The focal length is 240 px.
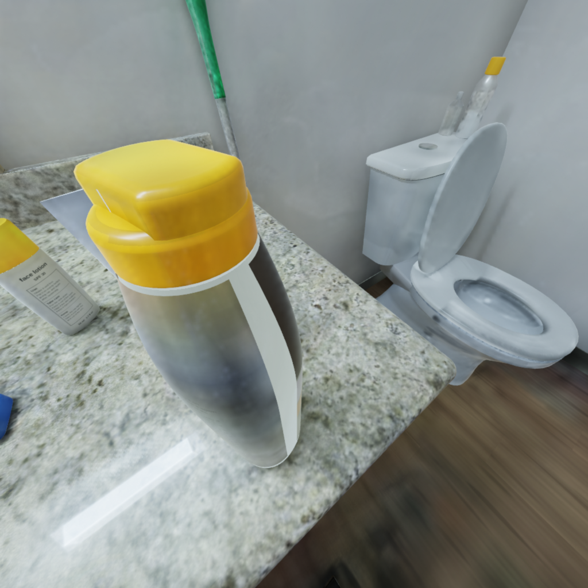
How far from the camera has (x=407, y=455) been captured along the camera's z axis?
2.865 ft

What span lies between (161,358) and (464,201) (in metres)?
0.962

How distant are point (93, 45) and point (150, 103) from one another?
8.2 cm

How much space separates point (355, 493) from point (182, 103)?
3.833ft

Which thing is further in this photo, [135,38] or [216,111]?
[216,111]

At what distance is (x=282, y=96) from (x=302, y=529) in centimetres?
68.4

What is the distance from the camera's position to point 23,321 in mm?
262

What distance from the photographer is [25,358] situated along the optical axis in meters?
0.232

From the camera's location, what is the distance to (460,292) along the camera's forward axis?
3.260 ft

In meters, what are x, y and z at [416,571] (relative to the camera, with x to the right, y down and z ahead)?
(0.357, 0.810, 0.687)

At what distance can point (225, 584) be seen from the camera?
5.32 inches

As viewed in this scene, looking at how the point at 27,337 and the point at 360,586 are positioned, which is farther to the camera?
the point at 360,586

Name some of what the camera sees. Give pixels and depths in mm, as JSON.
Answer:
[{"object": "green handled pole", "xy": [208, 46], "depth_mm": 360}, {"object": "face lotion container", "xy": [54, 300], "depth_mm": 221}, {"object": "toilet lid", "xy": [444, 217], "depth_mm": 732}]

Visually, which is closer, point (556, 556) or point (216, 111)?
point (216, 111)

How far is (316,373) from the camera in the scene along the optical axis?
217 millimetres

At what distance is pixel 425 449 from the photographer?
884 mm

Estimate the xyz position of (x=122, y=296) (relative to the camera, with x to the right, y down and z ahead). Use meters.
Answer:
(-0.208, 0.003, 0.285)

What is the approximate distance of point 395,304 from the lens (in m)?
1.106
